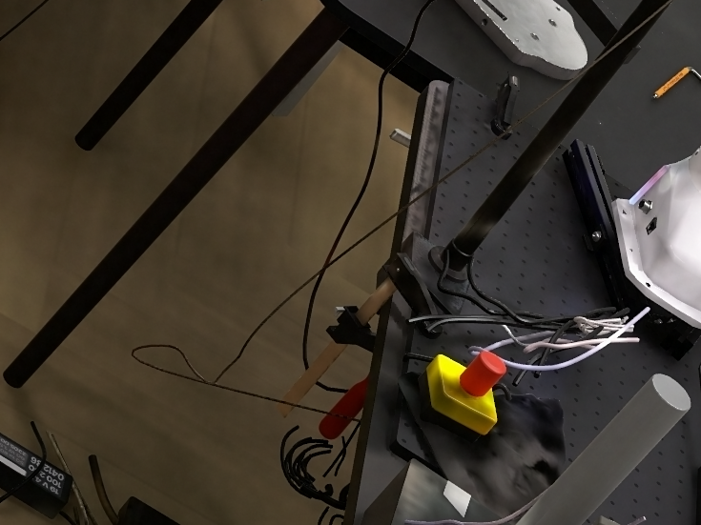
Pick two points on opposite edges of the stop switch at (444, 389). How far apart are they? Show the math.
Actual span ≈ 8.3 cm
Edge pixels: (418, 385), (493, 399)
Span in pixels = √((493 - 418)² + (399 - 385)²) = 76 px
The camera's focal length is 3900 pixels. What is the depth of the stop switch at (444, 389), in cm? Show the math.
Distance from the camera = focal length · actual span / span in pixels = 3900 · 8.3 / 76 = 425.9 cm
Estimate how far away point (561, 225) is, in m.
4.729
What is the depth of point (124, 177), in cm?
576.0
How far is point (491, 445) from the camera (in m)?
4.237
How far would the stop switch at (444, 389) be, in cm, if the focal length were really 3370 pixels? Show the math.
Distance from the camera = focal length · actual span / span in pixels = 3370 · 8.3 / 76 = 368.0 cm
